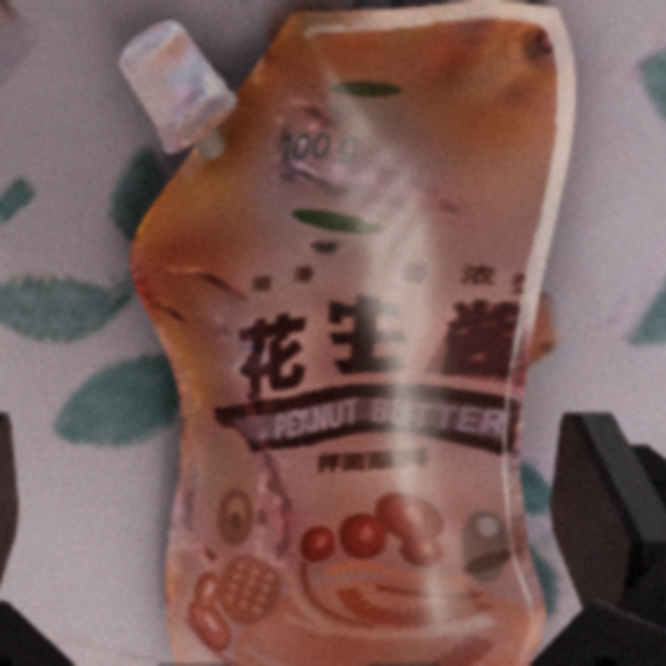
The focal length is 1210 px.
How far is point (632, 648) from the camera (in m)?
0.126
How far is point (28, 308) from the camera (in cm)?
29.2
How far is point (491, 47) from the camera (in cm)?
25.3
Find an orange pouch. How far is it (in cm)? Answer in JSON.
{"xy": [327, 345], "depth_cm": 27.3}
